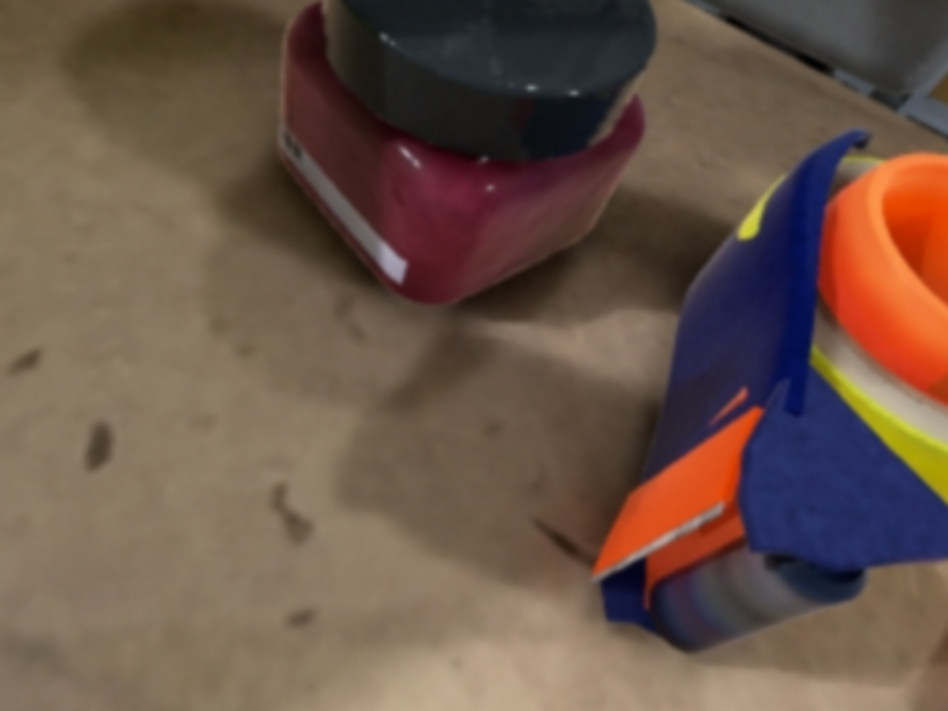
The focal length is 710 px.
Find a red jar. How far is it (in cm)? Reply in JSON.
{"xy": [445, 203], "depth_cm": 17.2}
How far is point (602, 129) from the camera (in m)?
0.178
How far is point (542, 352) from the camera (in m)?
0.209
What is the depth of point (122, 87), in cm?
23.2
